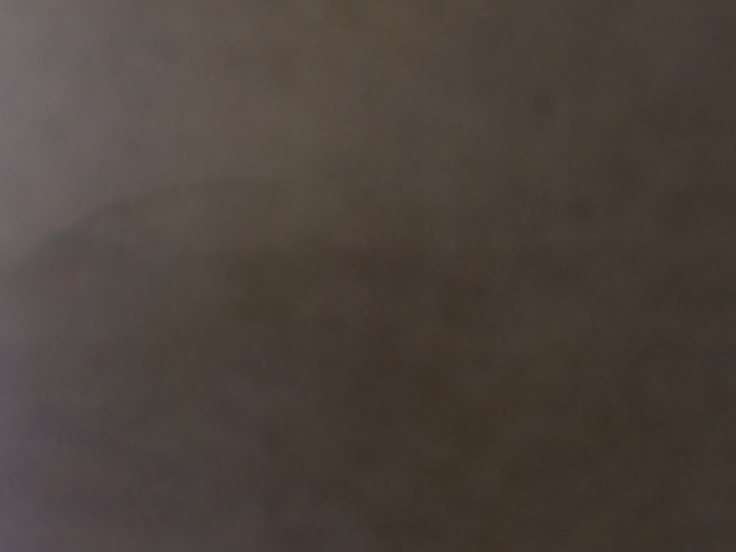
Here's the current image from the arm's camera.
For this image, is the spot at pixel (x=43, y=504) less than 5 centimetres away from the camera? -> no
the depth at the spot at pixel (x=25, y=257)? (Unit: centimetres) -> ~10.4 centimetres
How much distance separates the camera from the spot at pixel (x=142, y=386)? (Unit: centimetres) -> ~10.6 centimetres
